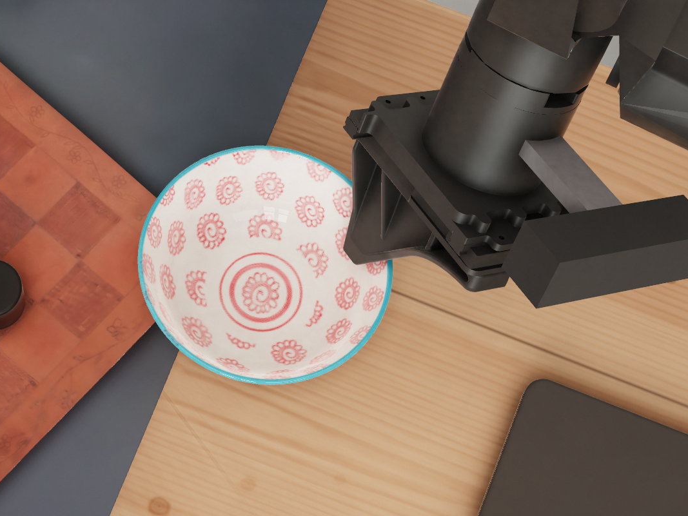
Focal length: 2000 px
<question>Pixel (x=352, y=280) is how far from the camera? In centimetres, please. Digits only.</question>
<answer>96.7</answer>
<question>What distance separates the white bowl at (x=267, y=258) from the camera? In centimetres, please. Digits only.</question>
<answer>98.3</answer>
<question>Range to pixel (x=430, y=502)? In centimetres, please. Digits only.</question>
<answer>96.2</answer>
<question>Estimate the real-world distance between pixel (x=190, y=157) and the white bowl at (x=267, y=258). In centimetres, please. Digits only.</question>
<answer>7.0</answer>
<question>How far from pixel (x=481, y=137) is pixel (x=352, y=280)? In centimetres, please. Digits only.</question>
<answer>14.8</answer>
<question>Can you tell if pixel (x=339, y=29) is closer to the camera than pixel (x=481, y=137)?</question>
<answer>No</answer>
